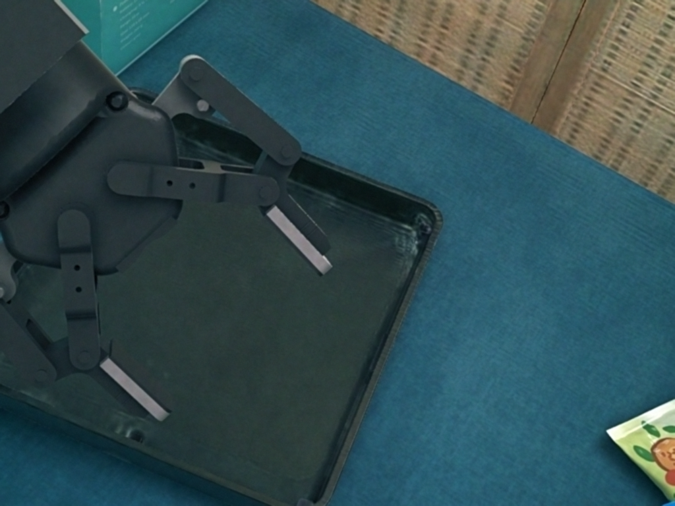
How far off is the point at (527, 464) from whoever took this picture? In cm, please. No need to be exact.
roughly 71 centimetres
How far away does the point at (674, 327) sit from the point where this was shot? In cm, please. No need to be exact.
roughly 80 centimetres
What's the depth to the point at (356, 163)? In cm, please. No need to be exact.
roughly 85 centimetres
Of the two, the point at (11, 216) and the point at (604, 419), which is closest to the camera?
the point at (11, 216)
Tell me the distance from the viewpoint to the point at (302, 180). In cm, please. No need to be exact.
roughly 82 centimetres
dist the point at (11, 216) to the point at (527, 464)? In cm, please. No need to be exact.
roughly 43 centimetres
